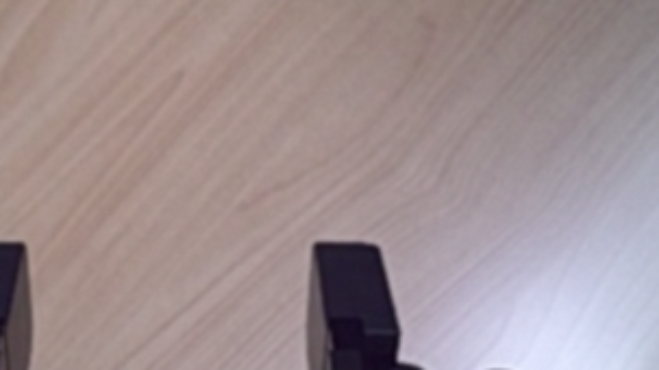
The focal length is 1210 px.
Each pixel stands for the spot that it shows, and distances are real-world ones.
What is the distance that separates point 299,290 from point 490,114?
0.293 feet

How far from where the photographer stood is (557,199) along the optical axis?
407mm

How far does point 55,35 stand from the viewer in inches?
18.45

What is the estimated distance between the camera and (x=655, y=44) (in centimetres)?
42.1

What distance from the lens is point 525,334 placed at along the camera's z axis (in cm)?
39.2

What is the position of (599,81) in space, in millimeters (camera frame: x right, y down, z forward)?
(90, -35, 419)

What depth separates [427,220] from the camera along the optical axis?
0.412 meters

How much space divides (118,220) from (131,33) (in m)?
0.077

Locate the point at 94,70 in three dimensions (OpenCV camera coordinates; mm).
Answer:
(-90, -44, 459)

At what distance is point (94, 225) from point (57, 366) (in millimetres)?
53

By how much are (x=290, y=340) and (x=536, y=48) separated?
0.132 meters

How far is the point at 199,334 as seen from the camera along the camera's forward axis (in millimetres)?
412

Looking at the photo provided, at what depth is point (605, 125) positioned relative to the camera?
41.3cm

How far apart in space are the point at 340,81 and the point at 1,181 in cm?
13.4

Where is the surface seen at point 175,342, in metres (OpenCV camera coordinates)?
(-0.053, 0.054, 0.412)

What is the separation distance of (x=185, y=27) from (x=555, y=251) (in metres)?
0.162

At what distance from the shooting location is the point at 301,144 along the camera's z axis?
431mm

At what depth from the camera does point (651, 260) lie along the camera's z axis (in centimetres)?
39.4
